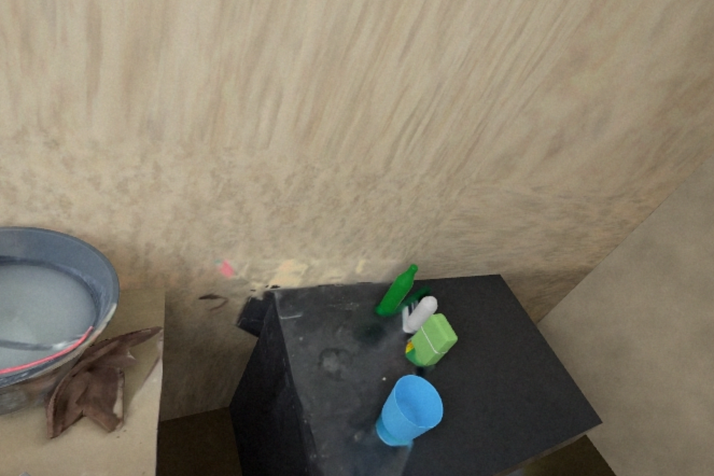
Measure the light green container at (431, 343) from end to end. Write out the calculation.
Physical size ≈ 9.5 cm
Endpoints: (420, 327), (446, 352)
Size in pixels = √((446 - 420)² + (352 - 327)²) = 36 px
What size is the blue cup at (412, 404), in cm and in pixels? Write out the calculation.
Physical size ≈ 14.4 cm
Endpoints: (383, 422), (436, 390)
Size in pixels = √((436 - 383)² + (422 - 390)²) = 62 px
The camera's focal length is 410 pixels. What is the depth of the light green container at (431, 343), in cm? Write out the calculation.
Depth = focal length · physical size / size in pixels = 410 · 9.5 / 36 = 108.2 cm
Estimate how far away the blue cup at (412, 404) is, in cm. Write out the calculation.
Depth = focal length · physical size / size in pixels = 410 · 14.4 / 62 = 95.2 cm
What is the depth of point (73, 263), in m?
0.740
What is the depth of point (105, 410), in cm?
69.6
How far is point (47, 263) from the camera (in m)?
0.739
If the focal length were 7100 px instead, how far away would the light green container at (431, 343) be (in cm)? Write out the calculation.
Depth = focal length · physical size / size in pixels = 7100 · 9.5 / 36 = 1873.6 cm
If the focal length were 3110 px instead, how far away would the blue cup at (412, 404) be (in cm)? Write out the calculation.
Depth = focal length · physical size / size in pixels = 3110 · 14.4 / 62 = 722.3 cm
